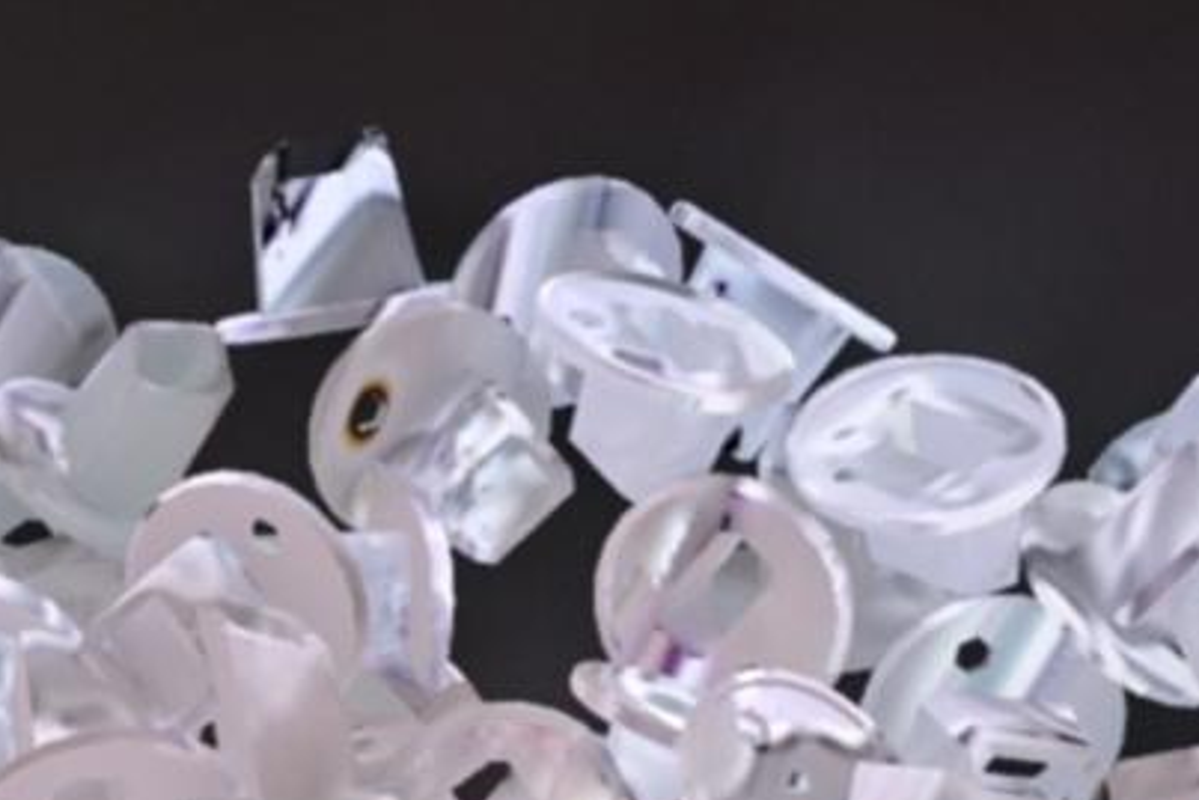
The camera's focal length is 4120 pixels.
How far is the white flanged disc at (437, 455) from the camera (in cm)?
54.8
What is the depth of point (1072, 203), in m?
0.55
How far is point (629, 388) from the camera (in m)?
0.50
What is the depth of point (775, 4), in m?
0.57
